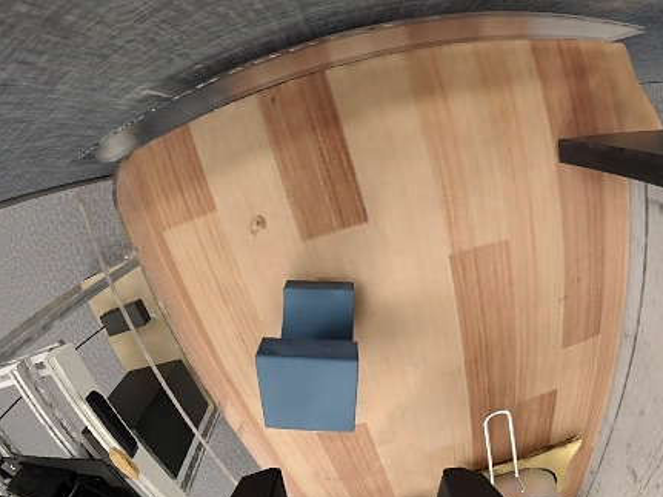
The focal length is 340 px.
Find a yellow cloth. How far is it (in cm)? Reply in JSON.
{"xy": [539, 459], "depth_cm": 19.7}
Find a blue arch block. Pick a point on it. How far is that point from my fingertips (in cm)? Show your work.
Where the fingertips would meet: at (361, 490), depth ≈ 8.9 cm
Blue arch block: at (299, 385), depth ≈ 9.7 cm
Ahead = object depth − fingertip depth = 9.7 − 8.9 = 0.8 cm
Right of the fingertips ≈ -1.8 cm
Down from the fingertips ≈ -3.1 cm
Straight-line distance = √(ahead² + right² + down²) = √(0.8² + (-1.8)² + (-3.1)²) = 3.7 cm
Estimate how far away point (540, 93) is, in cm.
11.6
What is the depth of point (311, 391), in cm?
9.8
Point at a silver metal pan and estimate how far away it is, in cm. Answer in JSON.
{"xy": [537, 483], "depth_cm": 18.9}
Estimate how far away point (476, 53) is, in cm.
11.0
